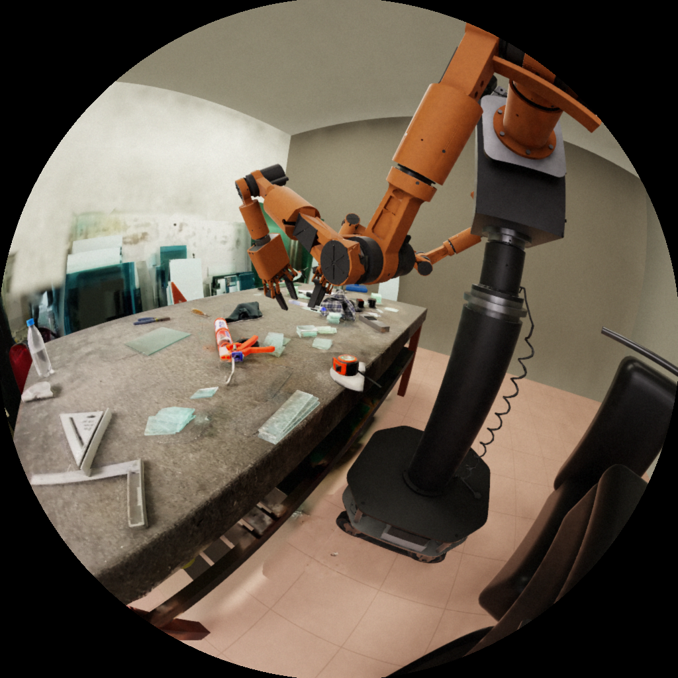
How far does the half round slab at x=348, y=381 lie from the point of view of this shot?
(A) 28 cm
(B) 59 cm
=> (B) 59 cm
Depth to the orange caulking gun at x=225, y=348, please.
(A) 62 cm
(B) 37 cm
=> (A) 62 cm
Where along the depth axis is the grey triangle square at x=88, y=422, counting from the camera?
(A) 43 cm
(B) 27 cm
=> (B) 27 cm
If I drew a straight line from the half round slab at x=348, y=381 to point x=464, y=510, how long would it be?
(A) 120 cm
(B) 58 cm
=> (B) 58 cm
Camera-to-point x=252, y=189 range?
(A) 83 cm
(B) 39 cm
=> (B) 39 cm
